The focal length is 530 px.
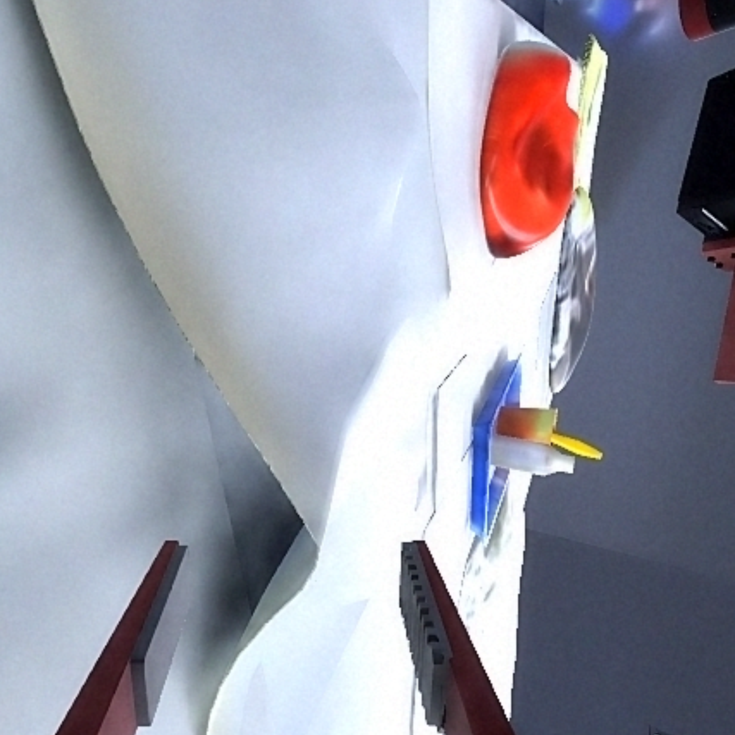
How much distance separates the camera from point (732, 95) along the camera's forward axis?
31.5cm

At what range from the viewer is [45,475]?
0.145 meters

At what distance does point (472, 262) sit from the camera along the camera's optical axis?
2.045 feet

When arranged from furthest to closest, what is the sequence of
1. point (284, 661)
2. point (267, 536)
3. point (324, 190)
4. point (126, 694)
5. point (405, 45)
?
1. point (405, 45)
2. point (284, 661)
3. point (267, 536)
4. point (324, 190)
5. point (126, 694)

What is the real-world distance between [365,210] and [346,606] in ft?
0.939

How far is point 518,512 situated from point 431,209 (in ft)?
2.437

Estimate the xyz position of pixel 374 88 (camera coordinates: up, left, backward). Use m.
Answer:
(0.120, -0.002, -0.228)

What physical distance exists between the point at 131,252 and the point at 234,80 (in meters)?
0.068

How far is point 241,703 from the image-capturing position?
265 mm

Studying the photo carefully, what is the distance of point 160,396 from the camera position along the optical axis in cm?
18.5

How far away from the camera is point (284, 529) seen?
11.34 inches

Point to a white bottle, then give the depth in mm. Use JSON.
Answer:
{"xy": [512, 457], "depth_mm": 811}

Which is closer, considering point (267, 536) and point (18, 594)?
point (18, 594)

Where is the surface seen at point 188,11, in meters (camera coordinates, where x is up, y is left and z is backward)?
(0.111, 0.056, -0.158)

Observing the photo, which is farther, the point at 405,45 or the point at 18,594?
the point at 405,45

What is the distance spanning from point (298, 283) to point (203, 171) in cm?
6.2

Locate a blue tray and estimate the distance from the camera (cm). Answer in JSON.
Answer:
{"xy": [484, 517], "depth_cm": 77.0}

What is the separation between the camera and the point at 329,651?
36.8 centimetres

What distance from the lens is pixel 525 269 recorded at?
1038 millimetres
